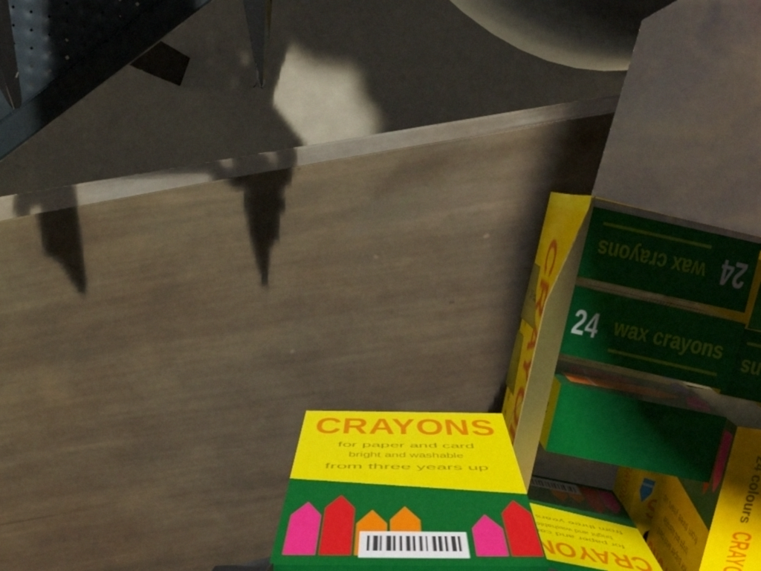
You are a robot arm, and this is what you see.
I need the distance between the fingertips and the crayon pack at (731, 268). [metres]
The gap is 0.182 m.
